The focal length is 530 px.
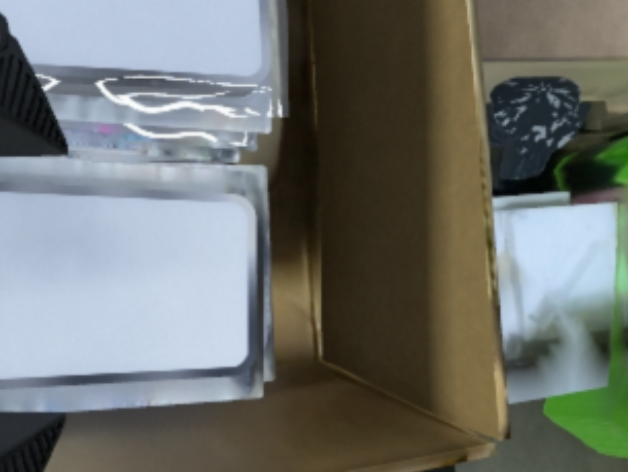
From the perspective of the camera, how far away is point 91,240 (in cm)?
20.1

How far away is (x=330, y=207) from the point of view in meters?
0.43

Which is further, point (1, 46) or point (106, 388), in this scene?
point (106, 388)

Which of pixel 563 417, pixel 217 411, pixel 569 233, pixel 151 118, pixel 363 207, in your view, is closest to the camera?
pixel 151 118

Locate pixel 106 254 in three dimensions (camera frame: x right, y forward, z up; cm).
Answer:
(-8.3, 20.3, -0.7)

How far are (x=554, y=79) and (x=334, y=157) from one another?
0.82 meters

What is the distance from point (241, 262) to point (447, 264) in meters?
0.12

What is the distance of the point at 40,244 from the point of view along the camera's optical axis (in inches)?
7.58

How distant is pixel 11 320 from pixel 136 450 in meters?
0.10

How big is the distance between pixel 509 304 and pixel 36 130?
0.93 metres

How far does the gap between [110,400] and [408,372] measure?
7.16 inches

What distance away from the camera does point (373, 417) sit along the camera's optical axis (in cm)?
29.6

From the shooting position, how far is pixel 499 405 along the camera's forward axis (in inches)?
10.08

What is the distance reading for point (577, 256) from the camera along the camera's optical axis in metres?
1.04

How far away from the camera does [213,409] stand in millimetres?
317

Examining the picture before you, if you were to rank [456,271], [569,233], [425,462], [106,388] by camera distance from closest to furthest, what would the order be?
[106,388] < [425,462] < [456,271] < [569,233]

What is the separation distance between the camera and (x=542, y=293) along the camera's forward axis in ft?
3.29

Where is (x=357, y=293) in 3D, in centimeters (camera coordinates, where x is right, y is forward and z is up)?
(2.9, 38.4, -4.1)

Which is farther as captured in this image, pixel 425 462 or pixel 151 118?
pixel 425 462

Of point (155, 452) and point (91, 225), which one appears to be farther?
point (155, 452)

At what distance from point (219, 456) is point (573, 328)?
3.060ft

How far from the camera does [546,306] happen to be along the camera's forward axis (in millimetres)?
1005

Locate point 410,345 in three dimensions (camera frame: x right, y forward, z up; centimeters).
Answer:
(5.5, 32.0, -6.4)
